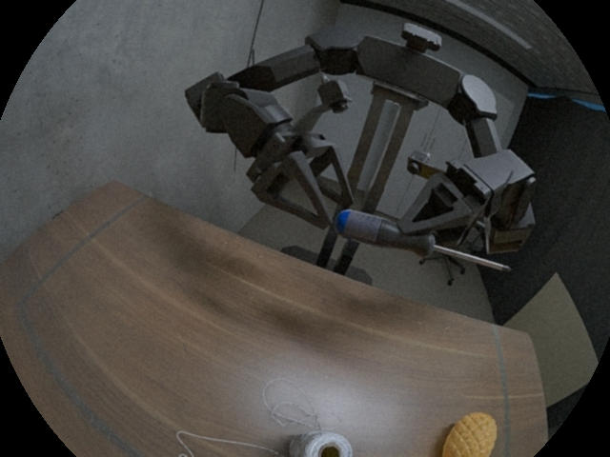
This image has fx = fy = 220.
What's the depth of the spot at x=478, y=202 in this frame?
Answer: 18.8cm
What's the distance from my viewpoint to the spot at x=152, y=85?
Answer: 54.1cm
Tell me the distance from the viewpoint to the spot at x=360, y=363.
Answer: 31.5cm
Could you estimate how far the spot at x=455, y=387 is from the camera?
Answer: 28.0cm
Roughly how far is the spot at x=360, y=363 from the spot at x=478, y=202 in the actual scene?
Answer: 29.7cm
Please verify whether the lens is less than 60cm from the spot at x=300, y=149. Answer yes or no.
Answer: yes
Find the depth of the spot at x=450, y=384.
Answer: 28.5cm
